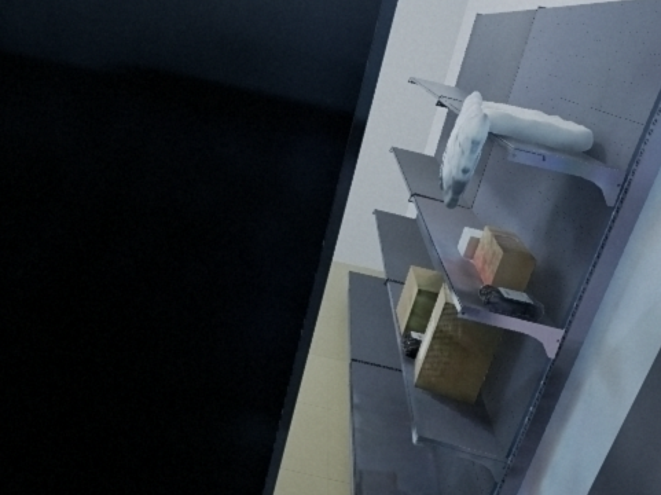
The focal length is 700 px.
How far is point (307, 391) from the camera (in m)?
3.67
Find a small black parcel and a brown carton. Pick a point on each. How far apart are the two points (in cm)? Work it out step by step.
Small black parcel: at (502, 304), depth ≈ 198.2 cm
Brown carton: at (510, 272), depth ≈ 213.2 cm
Offset in the image plane ≈ 13.4 cm
Depth offset = 213.2 − 198.2 = 15.0 cm
Straight-line distance = √(offset in the image plane² + depth offset²) = √(13.4² + 15.0²) = 20.1 cm
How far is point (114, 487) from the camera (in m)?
2.09
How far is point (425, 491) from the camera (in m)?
2.75
